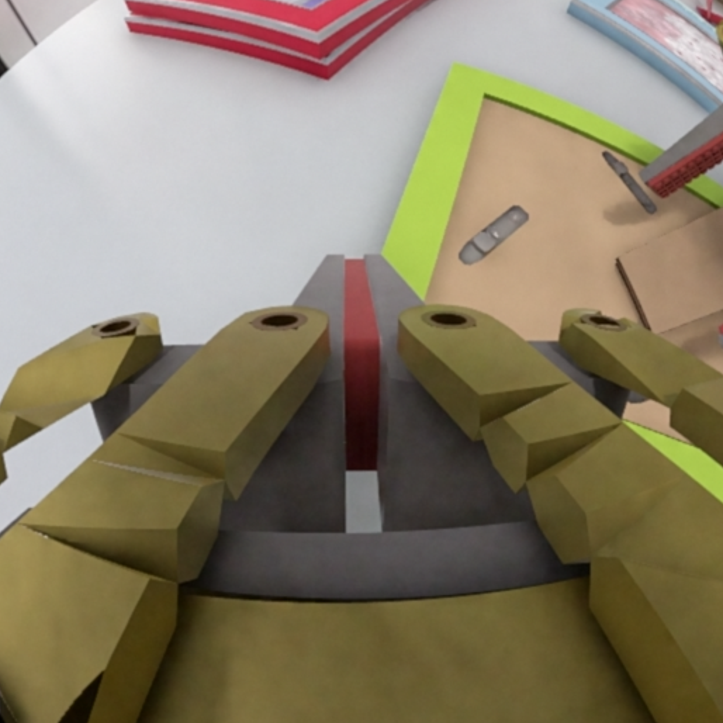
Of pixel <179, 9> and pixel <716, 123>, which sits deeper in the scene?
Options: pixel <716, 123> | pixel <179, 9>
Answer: pixel <179, 9>
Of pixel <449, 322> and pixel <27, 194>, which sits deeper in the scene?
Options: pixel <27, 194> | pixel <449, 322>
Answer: pixel <27, 194>
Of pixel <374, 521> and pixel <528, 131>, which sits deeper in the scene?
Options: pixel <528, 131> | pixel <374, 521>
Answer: pixel <528, 131>
